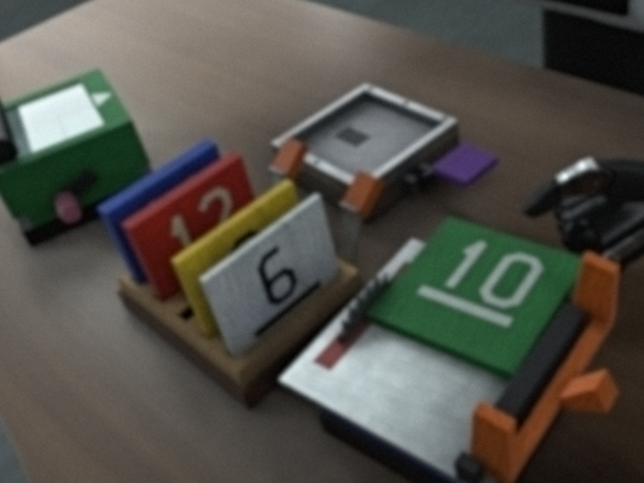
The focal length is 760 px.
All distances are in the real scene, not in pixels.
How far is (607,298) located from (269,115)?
1.799 feet

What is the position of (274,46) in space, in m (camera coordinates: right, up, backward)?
(-0.065, 0.270, -1.054)

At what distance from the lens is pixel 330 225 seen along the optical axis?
0.740 m

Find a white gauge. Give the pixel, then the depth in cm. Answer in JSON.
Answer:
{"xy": [243, 283], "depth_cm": 56.1}

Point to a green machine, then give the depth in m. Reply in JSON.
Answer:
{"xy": [70, 174], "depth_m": 0.782}

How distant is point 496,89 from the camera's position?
0.865 metres

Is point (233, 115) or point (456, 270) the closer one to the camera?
point (456, 270)

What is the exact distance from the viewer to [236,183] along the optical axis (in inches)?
25.69

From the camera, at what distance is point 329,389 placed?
49.5cm

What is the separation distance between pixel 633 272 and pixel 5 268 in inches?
23.62

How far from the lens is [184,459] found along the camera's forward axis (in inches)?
22.54

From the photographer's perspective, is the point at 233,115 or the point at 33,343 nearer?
the point at 33,343

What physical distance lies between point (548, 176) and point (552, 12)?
26.0 cm

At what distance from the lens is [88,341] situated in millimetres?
688

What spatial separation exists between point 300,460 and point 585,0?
1.901ft

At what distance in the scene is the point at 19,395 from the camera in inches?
25.82

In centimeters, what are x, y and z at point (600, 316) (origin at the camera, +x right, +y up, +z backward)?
(17.7, -4.8, -47.5)

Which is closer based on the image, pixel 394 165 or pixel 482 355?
pixel 482 355

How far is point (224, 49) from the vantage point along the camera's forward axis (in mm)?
1077
